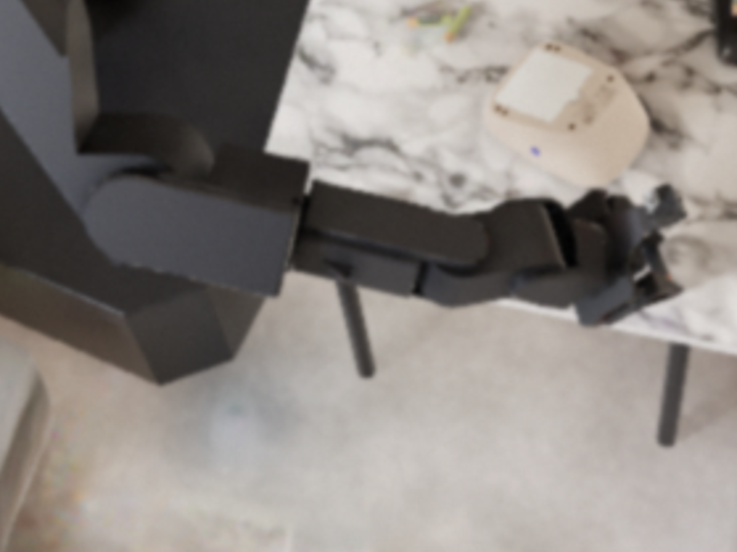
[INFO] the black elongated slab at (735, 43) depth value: 1.87 m
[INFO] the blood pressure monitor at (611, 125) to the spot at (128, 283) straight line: 0.55 m
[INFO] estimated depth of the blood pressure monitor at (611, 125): 1.80 m
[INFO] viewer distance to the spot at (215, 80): 2.16 m
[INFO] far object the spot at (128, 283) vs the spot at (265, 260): the spot at (128, 283)
